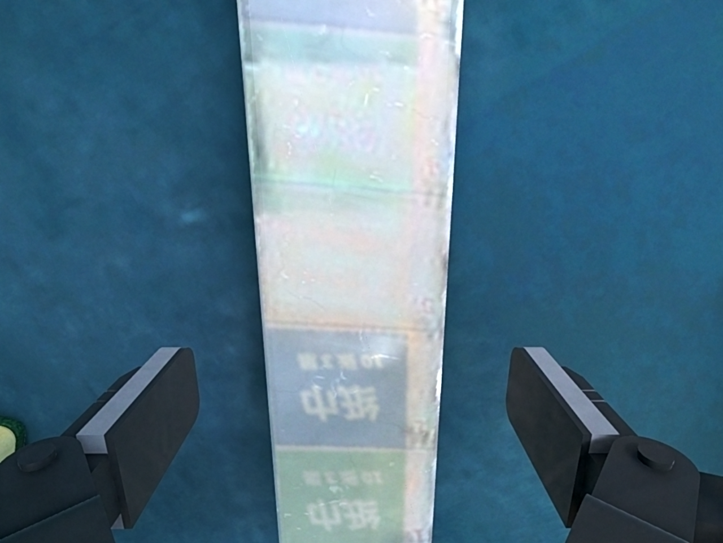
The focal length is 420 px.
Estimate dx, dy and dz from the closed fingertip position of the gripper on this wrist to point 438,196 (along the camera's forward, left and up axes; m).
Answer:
(0.037, -0.031, 0.055)

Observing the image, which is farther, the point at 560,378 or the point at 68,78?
the point at 68,78

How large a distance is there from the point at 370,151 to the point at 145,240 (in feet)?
0.415

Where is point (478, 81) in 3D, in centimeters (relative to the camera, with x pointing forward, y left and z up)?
(18.7, -5.2, 8.4)

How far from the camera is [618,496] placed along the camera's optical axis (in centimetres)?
6.2

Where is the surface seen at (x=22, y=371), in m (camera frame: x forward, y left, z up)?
(0.230, 0.185, -0.055)

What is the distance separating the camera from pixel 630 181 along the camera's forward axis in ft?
0.652

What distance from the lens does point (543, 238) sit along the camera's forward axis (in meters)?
0.207

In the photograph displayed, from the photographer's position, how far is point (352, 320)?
17.2 cm

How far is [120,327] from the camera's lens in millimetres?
222

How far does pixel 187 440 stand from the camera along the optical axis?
24.2 cm

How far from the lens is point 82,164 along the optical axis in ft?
0.651

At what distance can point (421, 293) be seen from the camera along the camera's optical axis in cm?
16.9

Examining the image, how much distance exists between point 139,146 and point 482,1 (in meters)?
0.165

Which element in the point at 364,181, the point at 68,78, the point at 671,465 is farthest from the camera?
the point at 68,78

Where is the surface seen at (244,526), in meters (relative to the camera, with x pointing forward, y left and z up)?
(0.259, 0.072, -0.157)

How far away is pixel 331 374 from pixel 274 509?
0.433 feet

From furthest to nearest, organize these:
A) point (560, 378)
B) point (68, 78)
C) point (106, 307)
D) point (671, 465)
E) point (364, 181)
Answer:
point (106, 307)
point (68, 78)
point (364, 181)
point (560, 378)
point (671, 465)

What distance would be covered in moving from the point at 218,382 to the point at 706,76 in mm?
277

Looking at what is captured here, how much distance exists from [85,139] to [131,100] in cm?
3.0

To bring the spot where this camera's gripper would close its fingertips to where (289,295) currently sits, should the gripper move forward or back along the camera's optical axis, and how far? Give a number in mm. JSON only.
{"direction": "forward", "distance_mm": 49}

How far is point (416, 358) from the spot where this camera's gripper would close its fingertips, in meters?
0.063

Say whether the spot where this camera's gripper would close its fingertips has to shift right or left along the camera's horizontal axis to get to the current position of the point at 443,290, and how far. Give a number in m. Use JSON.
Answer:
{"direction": "right", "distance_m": 0.035}

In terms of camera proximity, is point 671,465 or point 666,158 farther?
point 666,158

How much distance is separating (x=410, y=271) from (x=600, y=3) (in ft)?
0.459

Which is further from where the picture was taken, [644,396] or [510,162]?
[644,396]

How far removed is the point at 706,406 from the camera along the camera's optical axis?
233 mm
